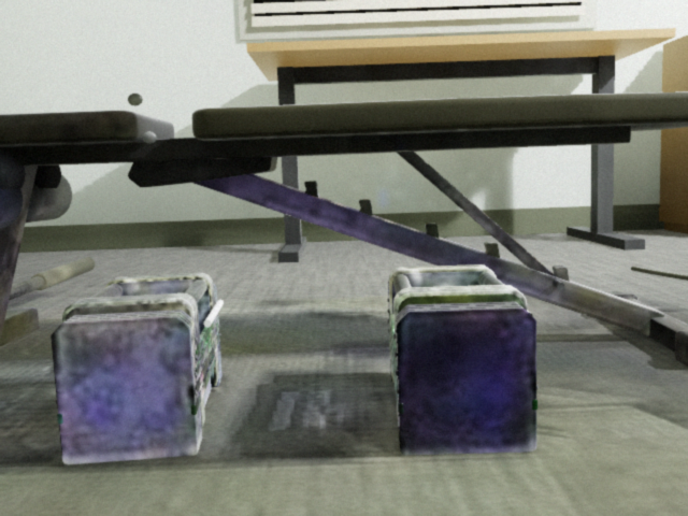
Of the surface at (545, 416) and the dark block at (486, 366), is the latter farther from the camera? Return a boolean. False
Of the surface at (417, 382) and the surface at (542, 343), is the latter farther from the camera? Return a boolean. True
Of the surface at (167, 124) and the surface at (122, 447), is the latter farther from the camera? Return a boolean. False
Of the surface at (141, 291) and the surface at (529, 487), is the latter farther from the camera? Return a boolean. False
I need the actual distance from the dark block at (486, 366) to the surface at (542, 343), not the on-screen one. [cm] About 48.7 centimeters
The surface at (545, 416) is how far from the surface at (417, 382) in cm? About 20.6 centimeters
